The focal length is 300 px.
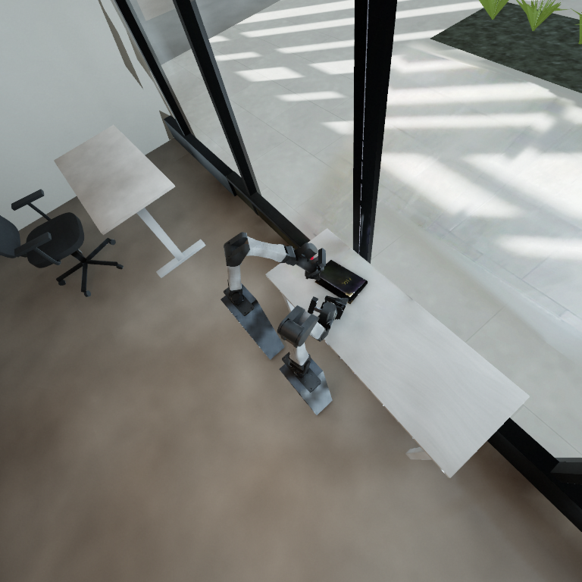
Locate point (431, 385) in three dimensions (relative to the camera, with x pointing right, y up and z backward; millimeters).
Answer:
(582, -391, -1251)

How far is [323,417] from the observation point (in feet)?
6.397

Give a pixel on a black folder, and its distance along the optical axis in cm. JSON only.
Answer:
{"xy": [343, 285], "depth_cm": 149.2}

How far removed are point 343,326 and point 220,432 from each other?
1203 mm

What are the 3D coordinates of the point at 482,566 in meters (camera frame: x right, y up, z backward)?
(0.948, -1.364, -1.497)

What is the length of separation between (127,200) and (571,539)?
324.8 centimetres

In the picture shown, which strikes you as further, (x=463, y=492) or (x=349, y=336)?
(x=463, y=492)

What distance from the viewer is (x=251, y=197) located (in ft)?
8.791

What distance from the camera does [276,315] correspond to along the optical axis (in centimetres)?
235.8

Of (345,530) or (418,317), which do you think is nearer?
(418,317)

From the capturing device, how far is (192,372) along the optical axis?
7.386 feet

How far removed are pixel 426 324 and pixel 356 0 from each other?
1.169 m

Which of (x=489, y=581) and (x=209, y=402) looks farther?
(x=209, y=402)

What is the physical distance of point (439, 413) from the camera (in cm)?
119.8

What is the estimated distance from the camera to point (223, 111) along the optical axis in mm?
2058

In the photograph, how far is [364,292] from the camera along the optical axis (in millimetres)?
1508

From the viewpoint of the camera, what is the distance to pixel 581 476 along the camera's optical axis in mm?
1246

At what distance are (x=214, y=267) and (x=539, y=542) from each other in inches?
106.05
